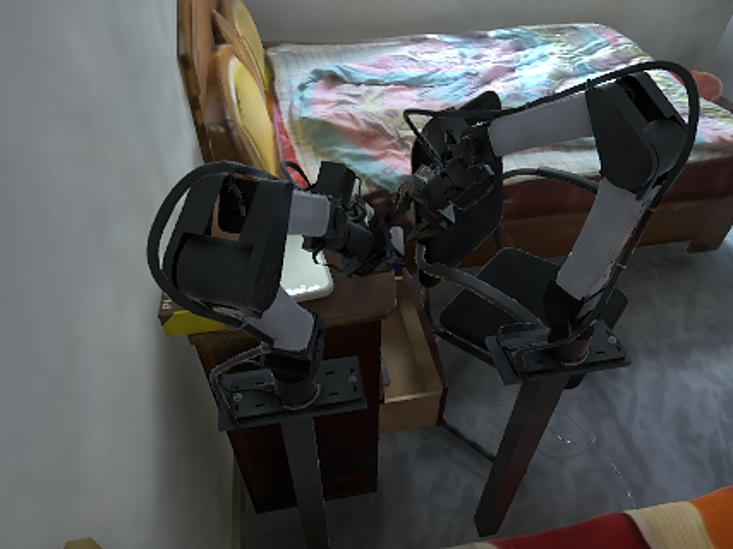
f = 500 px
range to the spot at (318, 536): 45 inches
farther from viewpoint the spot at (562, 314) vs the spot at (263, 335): the spot at (562, 314)
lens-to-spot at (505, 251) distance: 62 inches
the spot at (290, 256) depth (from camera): 40 inches
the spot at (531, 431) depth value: 39 inches
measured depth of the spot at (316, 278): 38 inches
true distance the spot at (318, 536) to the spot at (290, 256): 25 inches
